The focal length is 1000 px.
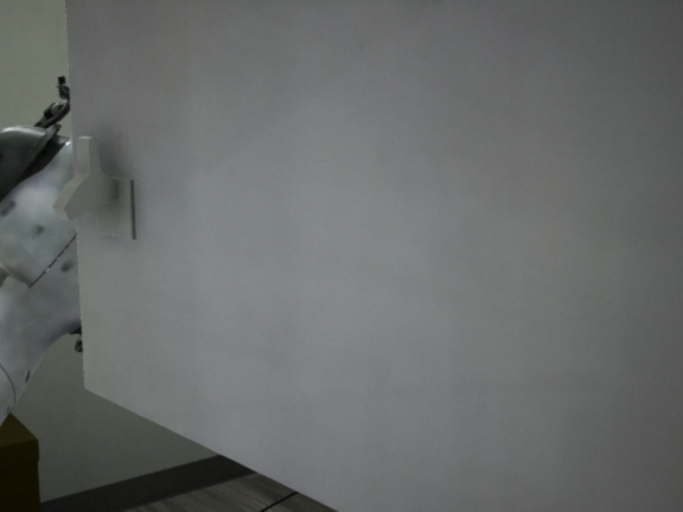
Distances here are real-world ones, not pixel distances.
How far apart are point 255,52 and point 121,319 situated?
0.131 meters

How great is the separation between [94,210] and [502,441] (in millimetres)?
204

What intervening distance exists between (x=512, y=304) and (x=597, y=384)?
0.027m

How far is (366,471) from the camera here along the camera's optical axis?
0.282 meters

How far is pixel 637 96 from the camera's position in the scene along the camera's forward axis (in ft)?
0.672

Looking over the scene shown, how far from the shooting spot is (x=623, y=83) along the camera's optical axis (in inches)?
8.14

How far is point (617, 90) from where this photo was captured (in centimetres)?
20.8

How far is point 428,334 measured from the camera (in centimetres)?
25.7

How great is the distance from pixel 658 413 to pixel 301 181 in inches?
4.80

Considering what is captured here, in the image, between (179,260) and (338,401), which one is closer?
(338,401)

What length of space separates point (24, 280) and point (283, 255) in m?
0.588

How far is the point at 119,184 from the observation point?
363mm

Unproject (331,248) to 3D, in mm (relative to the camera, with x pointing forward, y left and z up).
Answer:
(282, 3, 2)

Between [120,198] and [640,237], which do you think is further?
[120,198]

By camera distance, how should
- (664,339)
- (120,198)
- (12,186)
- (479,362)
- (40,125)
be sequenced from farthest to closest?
(40,125), (12,186), (120,198), (479,362), (664,339)

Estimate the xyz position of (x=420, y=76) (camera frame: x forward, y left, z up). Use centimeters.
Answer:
(24.8, -1.9, 4.4)

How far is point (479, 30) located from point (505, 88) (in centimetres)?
1.5

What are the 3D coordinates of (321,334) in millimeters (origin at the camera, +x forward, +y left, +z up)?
(289, 6, -23)

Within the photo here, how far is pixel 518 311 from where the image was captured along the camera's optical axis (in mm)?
234

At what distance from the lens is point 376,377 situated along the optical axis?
27.4 cm

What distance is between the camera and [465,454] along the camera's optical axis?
9.95 inches

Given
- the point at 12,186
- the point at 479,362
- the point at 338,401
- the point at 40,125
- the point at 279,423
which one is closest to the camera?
the point at 479,362

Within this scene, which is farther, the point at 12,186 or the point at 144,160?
the point at 12,186
